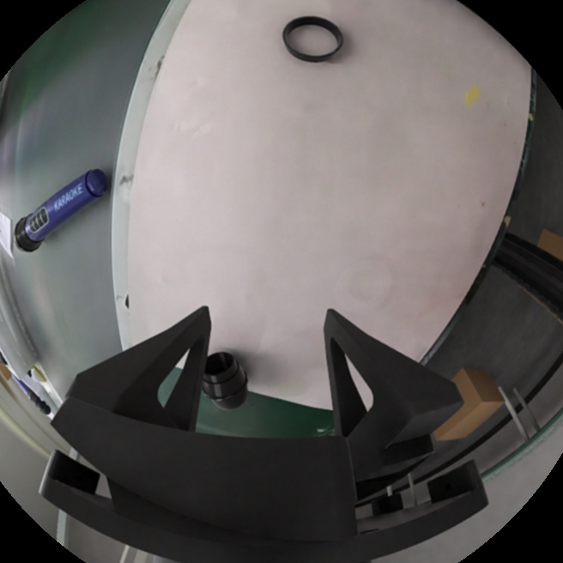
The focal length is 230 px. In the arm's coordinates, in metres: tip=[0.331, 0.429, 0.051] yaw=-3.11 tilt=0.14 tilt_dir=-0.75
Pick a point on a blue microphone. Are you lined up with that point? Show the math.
Blue microphone: at (91, 188)
Going straight down, the gripper lands at: (279, 260)
Error right in the image ≈ -0.176 m
Error up in the image ≈ 0.072 m
Image right, in the arm's axes = (cos(yaw), sin(yaw)) = (cos(-3.11), sin(-3.11)) = (-1.000, -0.032)
Image up, in the arm's axes = (-sin(yaw), cos(yaw)) = (0.032, -1.000)
Move = error right × image right + error up × image up = -0.176 × (-1.000, -0.032) + 0.072 × (0.032, -1.000) = (0.178, -0.066) m
Goal = tip + move = (0.331, 0.429) + (0.178, -0.066) = (0.509, 0.363) m
Length of the move = √(0.178² + (-0.066)²) = 0.190 m
Lined up (within 0.02 m)? 0.190 ≥ 0.02, so no
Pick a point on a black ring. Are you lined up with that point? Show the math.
Black ring: at (305, 21)
Going straight down, the gripper lands at: (279, 260)
Error right in the image ≈ 0.014 m
Error up in the image ≈ 0.203 m
Image right, in the arm's axes = (cos(yaw), sin(yaw)) = (cos(-3.11), sin(-3.11)) = (-1.000, -0.032)
Image up, in the arm's axes = (-sin(yaw), cos(yaw)) = (0.032, -1.000)
Move = error right × image right + error up × image up = 0.014 × (-1.000, -0.032) + 0.203 × (0.032, -1.000) = (-0.008, -0.203) m
Goal = tip + move = (0.331, 0.429) + (-0.008, -0.203) = (0.323, 0.226) m
Length of the move = √((-0.008)² + (-0.203)²) = 0.203 m
Lined up (within 0.02 m)? 0.203 ≥ 0.02, so no
